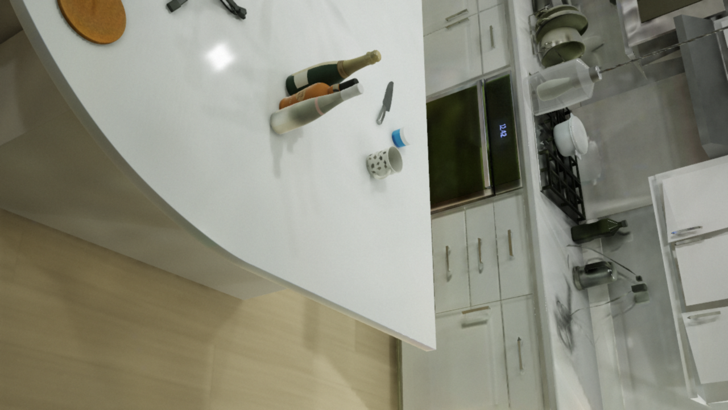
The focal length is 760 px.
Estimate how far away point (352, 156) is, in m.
2.535
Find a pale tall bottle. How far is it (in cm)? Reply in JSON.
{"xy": [310, 108], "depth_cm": 213.0}
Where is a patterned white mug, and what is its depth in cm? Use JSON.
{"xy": [383, 164], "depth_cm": 255.4}
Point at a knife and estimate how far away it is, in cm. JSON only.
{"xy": [388, 95], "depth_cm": 285.1}
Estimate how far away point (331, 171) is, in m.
2.411
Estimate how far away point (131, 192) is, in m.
2.360
